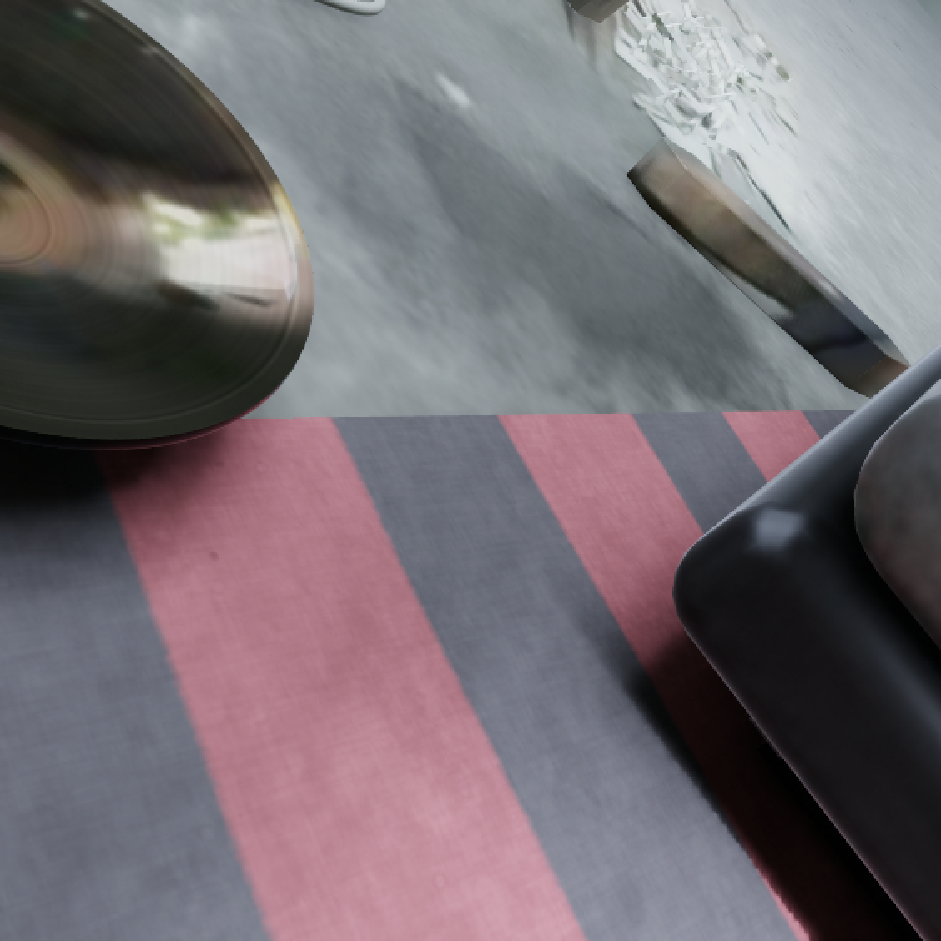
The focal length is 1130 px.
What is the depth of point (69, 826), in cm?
28.6
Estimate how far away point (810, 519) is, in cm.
39.4
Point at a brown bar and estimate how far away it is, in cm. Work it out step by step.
Pixel: (673, 192)
Edge pixels: (745, 295), (791, 245)
Size in pixels = sqrt((791 - 745)**2 + (295 - 245)**2) = 68 px
True size ~ 5.1 cm
Depth = focal length * true size / size in pixels = 1130 * 5.1 / 68 = 84.8 cm
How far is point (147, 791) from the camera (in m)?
0.305
